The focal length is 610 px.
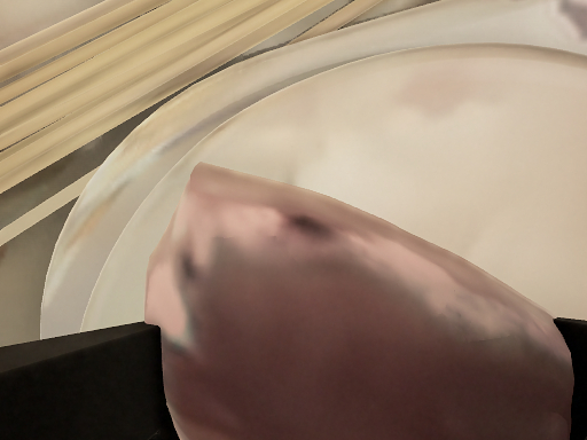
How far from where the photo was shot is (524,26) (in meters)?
0.109

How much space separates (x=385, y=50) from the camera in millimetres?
110

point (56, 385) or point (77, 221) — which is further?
point (77, 221)

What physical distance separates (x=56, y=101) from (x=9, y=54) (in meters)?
0.015

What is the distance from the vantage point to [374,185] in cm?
10.2

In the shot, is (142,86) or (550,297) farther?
(142,86)

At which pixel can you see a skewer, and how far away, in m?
(182,31), 0.130 m

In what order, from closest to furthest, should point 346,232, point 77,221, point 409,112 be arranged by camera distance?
point 346,232 → point 409,112 → point 77,221

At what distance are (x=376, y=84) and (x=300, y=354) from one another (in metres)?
0.058

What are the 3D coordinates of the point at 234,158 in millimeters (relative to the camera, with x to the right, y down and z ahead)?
(-10, -10, 101)

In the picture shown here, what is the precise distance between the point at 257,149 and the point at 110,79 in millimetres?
53

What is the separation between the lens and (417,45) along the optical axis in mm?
110

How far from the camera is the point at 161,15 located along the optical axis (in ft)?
0.432

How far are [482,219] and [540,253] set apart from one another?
12 millimetres

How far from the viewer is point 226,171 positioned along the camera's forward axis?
64 millimetres

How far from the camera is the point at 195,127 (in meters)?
0.114

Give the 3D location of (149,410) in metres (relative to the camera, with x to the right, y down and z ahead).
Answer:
(-0.013, 0.017, 0.054)

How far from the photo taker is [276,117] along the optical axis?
99 mm
